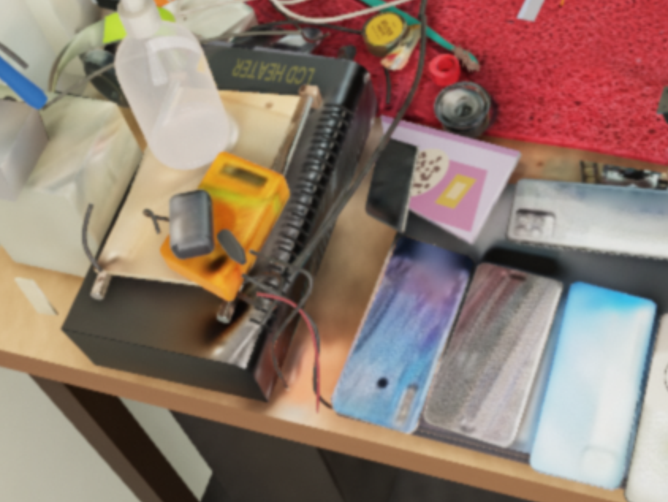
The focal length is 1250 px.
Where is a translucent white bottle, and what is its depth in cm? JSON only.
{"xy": [176, 105], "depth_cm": 108.6}
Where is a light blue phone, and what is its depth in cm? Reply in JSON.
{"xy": [591, 412], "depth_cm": 103.9}
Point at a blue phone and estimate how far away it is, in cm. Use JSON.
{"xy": [382, 395], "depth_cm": 108.8}
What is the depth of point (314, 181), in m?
1.168
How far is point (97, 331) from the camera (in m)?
1.123
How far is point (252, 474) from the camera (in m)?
1.688
